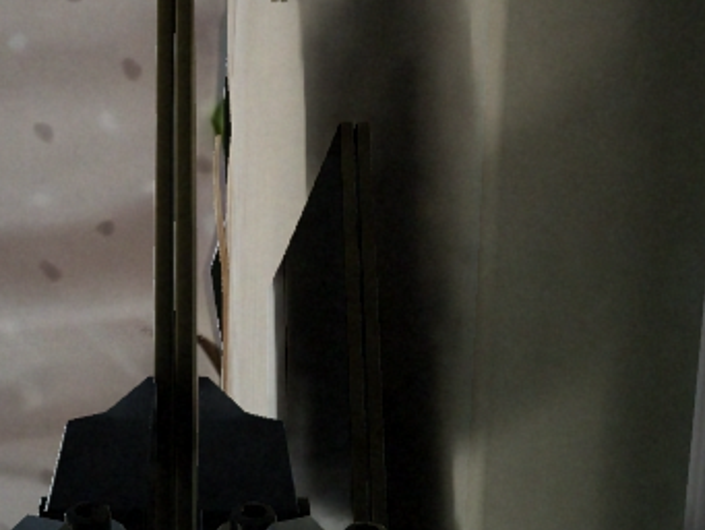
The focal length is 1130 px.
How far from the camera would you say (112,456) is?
0.505 feet

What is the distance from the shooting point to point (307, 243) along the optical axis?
0.303 m

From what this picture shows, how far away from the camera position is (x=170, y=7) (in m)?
0.202

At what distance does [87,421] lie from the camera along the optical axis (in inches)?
6.45

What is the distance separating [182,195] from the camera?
19.7cm

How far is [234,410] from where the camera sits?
17.3 centimetres

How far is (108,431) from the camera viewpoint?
0.529ft

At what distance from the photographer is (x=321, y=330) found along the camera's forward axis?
0.273 meters
